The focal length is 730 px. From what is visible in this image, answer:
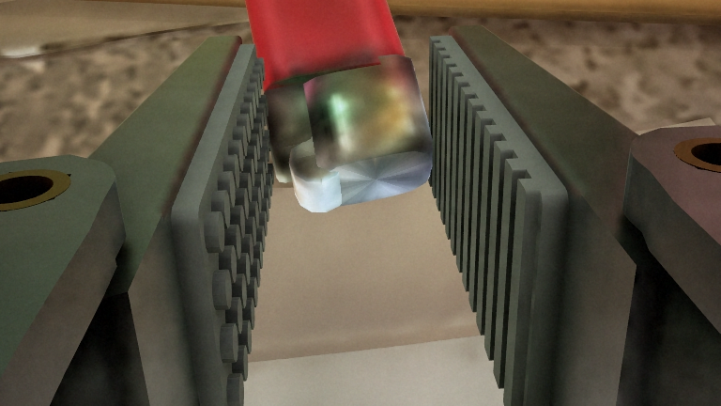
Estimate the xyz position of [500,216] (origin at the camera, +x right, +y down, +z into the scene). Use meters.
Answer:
(0.012, 0.001, 0.064)

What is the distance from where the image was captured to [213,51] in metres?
0.093

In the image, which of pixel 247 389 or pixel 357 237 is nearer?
pixel 247 389

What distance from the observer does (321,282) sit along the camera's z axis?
0.531ft

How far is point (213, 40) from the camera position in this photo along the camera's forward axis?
0.098m

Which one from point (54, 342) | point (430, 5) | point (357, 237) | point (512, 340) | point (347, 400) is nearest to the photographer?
point (54, 342)

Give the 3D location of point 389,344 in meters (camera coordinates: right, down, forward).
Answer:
(0.006, 0.030, 0.155)

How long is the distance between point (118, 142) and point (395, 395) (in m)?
0.097

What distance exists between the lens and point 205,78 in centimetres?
8.1

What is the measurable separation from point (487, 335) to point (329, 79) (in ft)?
0.164

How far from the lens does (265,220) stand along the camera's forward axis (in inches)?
3.59

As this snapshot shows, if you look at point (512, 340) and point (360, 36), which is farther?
point (360, 36)

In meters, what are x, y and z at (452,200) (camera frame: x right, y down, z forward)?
(0.011, 0.000, 0.087)

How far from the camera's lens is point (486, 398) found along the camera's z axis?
14.6cm

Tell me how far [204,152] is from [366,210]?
0.109 meters

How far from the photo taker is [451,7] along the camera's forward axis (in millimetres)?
188

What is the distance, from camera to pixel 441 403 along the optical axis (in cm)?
14.5

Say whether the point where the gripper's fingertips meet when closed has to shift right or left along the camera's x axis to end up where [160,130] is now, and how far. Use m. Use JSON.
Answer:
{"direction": "left", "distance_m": 0.016}

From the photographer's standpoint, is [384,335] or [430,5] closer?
[384,335]

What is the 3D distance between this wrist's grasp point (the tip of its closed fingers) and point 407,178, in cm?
1.2

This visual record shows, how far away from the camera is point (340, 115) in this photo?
0.339ft

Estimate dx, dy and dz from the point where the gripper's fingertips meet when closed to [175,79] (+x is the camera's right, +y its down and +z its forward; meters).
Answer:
(-0.019, -0.002, -0.022)

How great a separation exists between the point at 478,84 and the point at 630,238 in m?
0.038

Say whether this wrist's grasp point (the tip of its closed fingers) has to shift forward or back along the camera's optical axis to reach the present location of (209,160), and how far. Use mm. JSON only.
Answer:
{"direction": "back", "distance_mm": 42}

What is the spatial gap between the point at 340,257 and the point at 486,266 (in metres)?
0.096

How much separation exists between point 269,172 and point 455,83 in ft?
0.113

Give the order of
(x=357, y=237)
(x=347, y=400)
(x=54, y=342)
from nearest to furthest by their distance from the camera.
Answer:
1. (x=54, y=342)
2. (x=347, y=400)
3. (x=357, y=237)
